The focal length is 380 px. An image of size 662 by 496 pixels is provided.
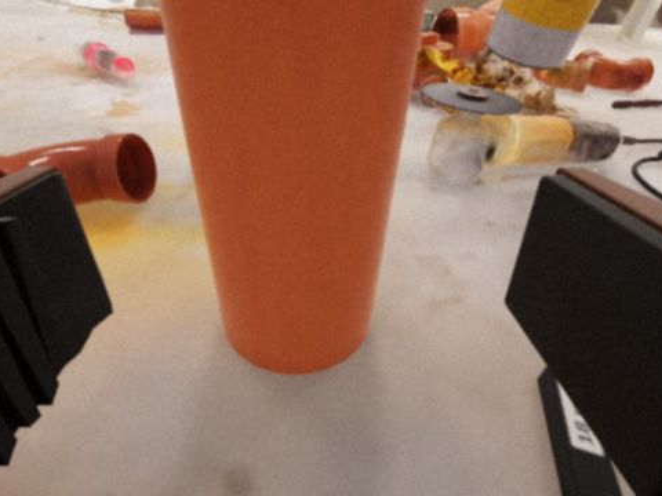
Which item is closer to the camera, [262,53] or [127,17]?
[262,53]

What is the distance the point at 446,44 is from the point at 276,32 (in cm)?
74.5

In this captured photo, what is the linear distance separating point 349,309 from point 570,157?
404 mm

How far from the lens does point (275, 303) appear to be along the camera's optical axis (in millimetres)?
199

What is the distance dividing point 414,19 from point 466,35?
83.9 centimetres

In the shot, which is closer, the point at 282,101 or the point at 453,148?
the point at 282,101

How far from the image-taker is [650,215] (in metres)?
0.04

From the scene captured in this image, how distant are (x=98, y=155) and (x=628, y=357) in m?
0.39

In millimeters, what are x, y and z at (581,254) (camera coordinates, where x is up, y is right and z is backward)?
(-1, 33, -51)

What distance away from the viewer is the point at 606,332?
0.152 ft

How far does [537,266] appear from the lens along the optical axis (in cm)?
6.1

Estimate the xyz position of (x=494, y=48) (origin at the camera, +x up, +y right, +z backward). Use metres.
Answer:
(0.207, 0.169, -0.397)

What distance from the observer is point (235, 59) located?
5.01 inches

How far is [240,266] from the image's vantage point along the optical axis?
0.624 feet

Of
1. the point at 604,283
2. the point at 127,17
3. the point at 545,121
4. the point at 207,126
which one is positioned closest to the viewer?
the point at 604,283

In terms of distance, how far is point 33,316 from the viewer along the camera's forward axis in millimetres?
50

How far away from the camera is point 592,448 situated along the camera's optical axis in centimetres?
19.6

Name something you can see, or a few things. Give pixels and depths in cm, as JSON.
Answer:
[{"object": "orange pipe segment", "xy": [333, 130], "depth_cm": 14.3}, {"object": "yellow angle grinder", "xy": [464, 152], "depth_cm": 41.6}]
